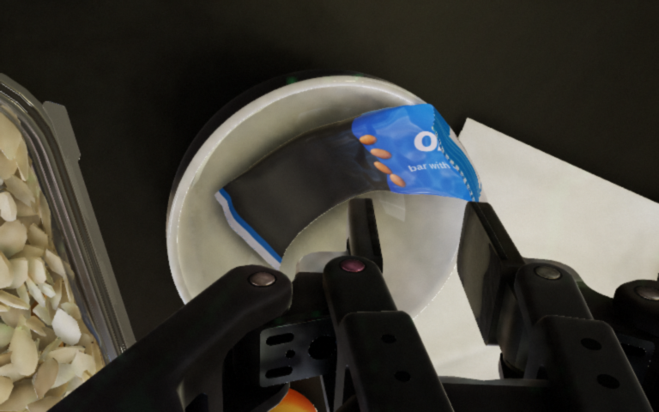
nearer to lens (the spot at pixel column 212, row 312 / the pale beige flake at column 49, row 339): the spot at pixel column 212, row 312
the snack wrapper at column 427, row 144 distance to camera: 232 millimeters
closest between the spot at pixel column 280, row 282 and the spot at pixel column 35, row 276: the spot at pixel column 280, row 282
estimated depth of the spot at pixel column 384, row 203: 278 millimeters
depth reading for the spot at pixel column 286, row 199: 268 millimeters
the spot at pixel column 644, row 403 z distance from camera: 88 millimeters
